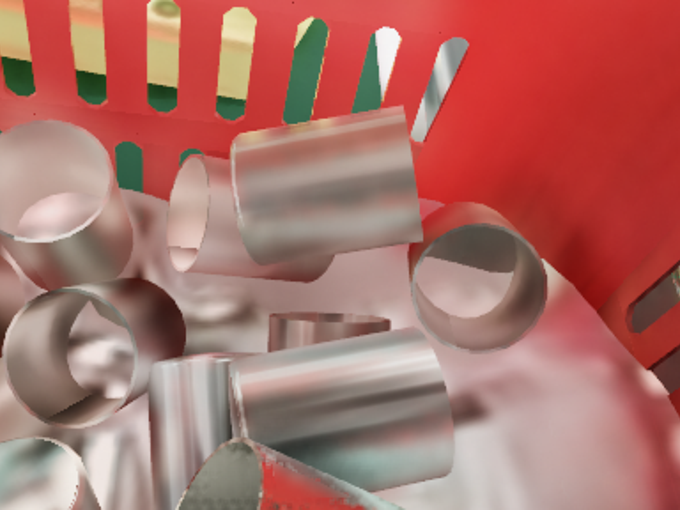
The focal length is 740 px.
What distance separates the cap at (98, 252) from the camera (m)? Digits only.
0.146
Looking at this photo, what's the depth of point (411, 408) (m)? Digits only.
0.114
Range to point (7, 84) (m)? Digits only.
0.234
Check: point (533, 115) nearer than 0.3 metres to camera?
yep
